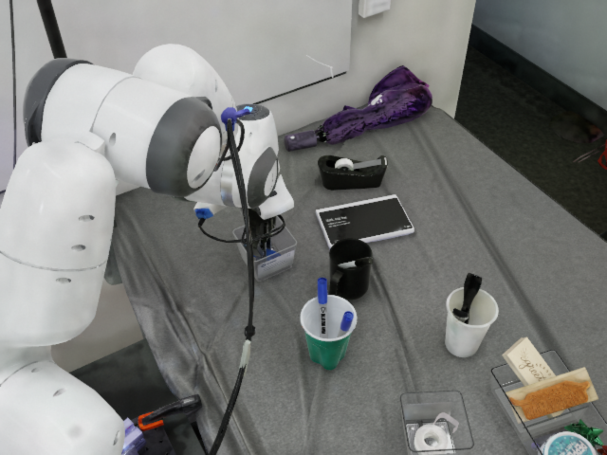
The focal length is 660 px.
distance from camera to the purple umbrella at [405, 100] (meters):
1.7
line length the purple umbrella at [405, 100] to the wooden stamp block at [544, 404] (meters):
0.9
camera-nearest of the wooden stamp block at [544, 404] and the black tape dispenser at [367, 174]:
wooden stamp block
